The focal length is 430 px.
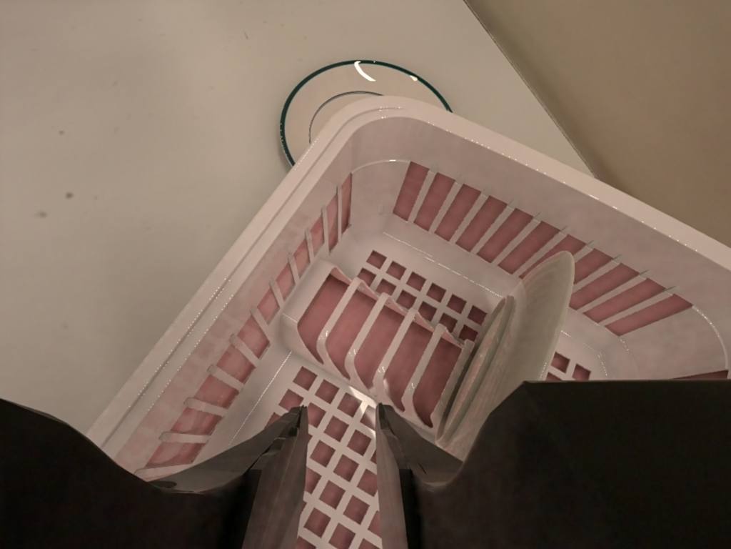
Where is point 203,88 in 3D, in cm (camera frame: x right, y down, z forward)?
(-16.7, -19.2, 44.0)

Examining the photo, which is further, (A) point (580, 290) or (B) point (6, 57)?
(B) point (6, 57)

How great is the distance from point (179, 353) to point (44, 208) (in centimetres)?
27.9

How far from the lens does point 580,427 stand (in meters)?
0.021

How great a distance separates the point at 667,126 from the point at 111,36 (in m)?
0.559

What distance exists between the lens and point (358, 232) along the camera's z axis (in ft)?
1.226

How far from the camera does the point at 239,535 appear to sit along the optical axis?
0.223 ft

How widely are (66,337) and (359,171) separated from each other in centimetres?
26.7

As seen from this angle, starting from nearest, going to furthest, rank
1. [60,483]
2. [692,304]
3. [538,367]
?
[60,483] < [538,367] < [692,304]

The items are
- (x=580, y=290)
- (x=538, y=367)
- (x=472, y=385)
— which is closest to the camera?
(x=538, y=367)

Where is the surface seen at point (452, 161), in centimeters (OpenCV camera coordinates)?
(5.8, -7.5, 28.3)

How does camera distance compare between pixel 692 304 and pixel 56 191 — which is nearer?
pixel 692 304

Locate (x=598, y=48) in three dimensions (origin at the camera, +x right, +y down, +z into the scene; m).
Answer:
(0.229, -0.222, 0.418)

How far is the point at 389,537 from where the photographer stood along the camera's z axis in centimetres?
9.3

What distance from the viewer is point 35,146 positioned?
0.395 meters

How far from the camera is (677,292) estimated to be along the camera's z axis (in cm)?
28.3

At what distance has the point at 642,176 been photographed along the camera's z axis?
0.426 meters

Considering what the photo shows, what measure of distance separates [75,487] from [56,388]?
36.8cm

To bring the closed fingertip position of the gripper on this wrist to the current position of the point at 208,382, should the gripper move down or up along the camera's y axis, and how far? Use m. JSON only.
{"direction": "down", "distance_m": 0.024}

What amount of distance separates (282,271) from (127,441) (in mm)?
119

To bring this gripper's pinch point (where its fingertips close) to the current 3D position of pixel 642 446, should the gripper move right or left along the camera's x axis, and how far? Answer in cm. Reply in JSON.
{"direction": "right", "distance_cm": 2.0}

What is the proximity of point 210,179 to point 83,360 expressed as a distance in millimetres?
187

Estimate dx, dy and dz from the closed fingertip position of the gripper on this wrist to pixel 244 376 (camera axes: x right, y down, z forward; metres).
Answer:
(-0.083, 0.039, 0.182)

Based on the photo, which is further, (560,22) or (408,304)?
(560,22)

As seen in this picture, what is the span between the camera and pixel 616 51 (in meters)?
0.403

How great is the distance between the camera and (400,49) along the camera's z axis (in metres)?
0.491

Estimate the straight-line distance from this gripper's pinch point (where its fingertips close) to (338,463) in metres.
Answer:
0.221
